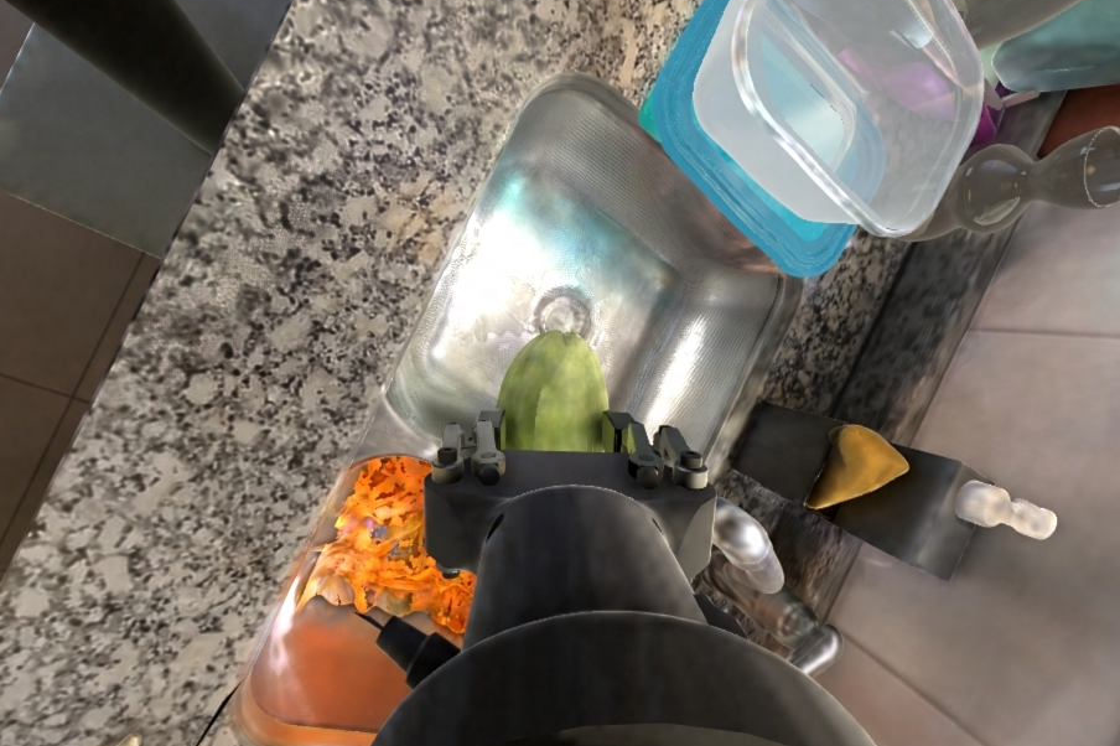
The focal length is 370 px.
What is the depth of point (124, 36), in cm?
39.9
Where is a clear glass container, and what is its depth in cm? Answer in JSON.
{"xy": [1077, 175], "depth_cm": 28.3}
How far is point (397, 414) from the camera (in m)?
0.309
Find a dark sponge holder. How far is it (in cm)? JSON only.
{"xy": [923, 540], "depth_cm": 27.7}
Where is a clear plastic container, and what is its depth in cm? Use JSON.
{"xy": [748, 74], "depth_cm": 24.0}
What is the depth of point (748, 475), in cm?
36.8
